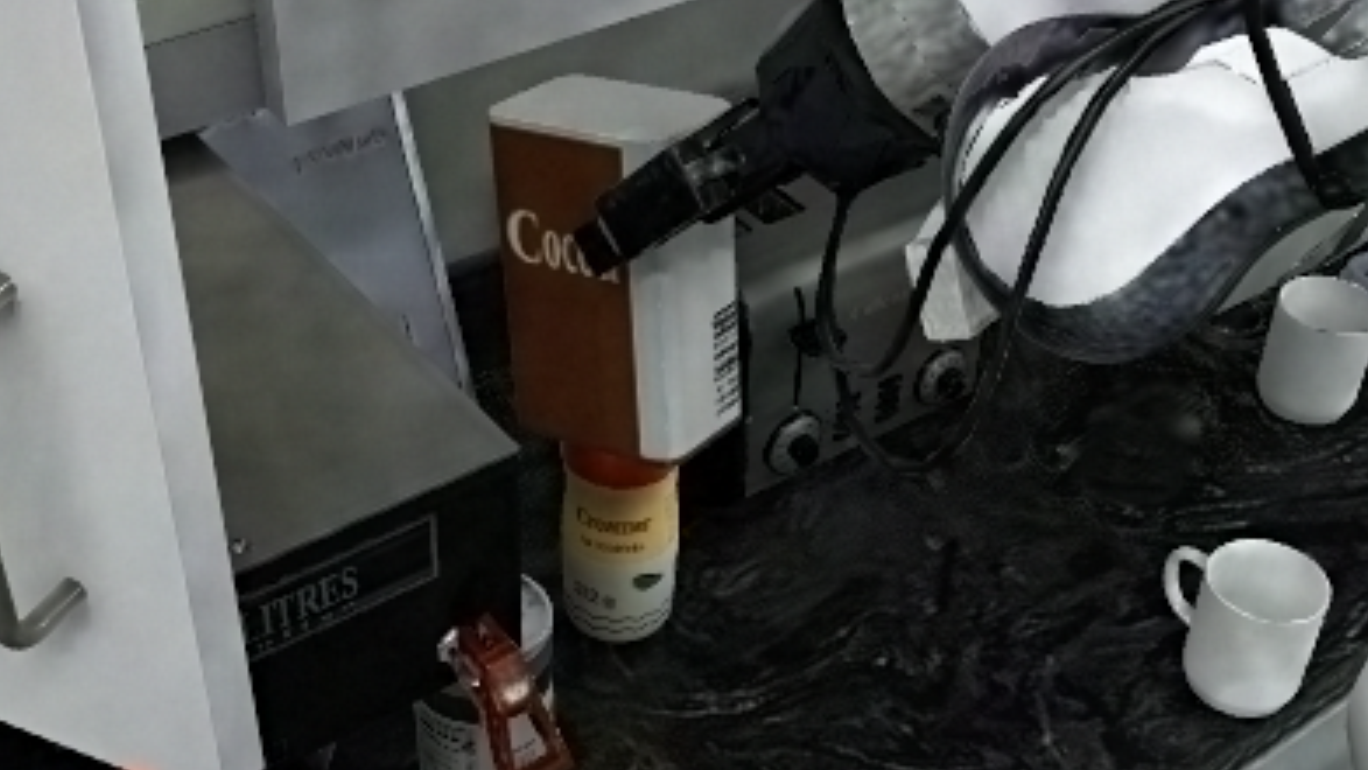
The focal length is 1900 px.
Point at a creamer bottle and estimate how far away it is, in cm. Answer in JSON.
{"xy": [600, 593], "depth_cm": 121.6}
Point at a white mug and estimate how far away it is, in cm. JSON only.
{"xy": [1250, 666], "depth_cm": 118.5}
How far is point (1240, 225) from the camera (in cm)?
50.8
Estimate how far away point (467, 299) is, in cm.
141.3
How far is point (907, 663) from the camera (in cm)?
124.7
